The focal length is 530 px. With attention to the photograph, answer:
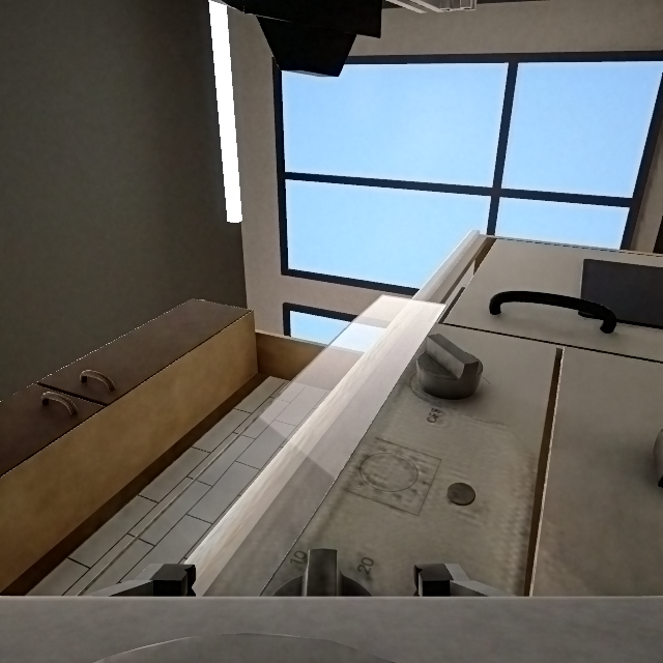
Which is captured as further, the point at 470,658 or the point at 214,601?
the point at 214,601

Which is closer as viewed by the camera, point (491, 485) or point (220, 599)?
point (220, 599)

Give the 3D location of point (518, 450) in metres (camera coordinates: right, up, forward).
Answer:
(0.095, -0.060, 0.267)

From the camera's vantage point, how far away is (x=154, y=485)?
632mm

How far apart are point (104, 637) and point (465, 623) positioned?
7.4 centimetres

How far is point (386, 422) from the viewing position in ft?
0.947

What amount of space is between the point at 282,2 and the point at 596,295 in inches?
14.06

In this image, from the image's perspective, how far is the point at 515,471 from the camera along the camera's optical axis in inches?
9.92

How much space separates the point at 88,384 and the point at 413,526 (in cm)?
51.2

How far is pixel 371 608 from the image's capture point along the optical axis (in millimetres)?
117

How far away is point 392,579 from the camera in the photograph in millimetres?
198

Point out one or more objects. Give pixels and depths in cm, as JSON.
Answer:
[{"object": "gray stove knob", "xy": [441, 364], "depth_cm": 31.5}, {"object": "cupboard door", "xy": [108, 382], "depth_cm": 60.4}]

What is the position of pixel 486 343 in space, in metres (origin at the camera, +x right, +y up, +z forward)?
(0.110, -0.008, 0.375)

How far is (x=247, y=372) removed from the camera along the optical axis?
33.11 inches

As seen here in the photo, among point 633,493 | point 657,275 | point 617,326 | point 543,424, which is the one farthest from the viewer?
point 657,275

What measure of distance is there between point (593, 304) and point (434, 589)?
0.981ft

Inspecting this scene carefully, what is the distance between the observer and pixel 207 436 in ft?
2.356

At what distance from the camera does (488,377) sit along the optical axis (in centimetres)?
33.2
